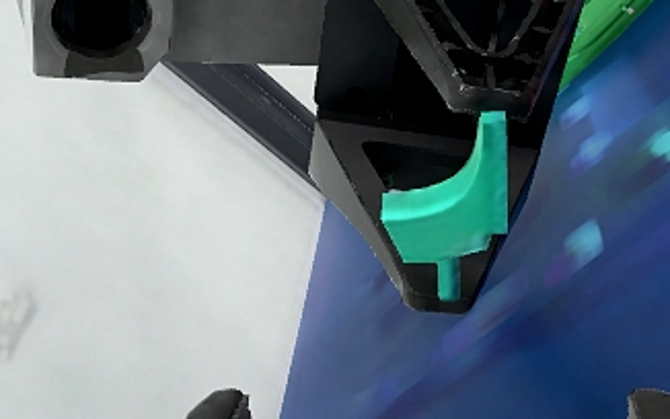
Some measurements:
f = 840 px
depth from camera for the teal trigger @ (469, 198)
(A) 9 cm (B) 15 cm
(B)
Give me the depth of the green lighter @ (613, 17).
(A) 23 cm (B) 46 cm (C) 11 cm (D) 5 cm
(B)
distance camera the spot at (477, 33)
(A) 11 cm (B) 22 cm
(B)
the depth at the spot at (194, 17)?
(A) 16 cm (B) 23 cm
(B)
how far is the teal trigger @ (469, 198) from the green lighter @ (613, 17) in real life
(A) 106 cm (B) 184 cm (C) 35 cm (D) 61 cm
(C)
how far behind the spot at (410, 226), depth-wise, is the spot at (344, 111)?
(A) 5 cm (B) 7 cm
(B)
Camera distance of the spot at (436, 103)?
(A) 14 cm (B) 71 cm (C) 41 cm (D) 24 cm
(D)
If I'm looking through this camera, how far away is the spot at (391, 50)?
(A) 7 cm (B) 15 cm (C) 22 cm (D) 10 cm
(C)
